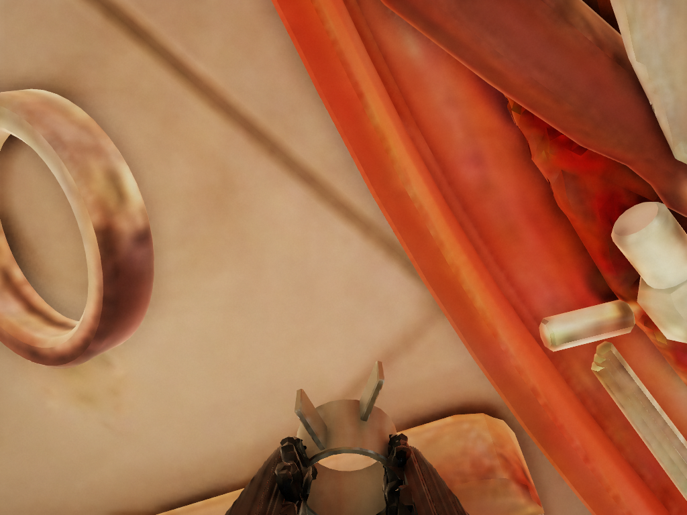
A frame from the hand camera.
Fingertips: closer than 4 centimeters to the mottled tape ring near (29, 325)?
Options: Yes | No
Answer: No
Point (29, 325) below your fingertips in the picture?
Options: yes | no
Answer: no
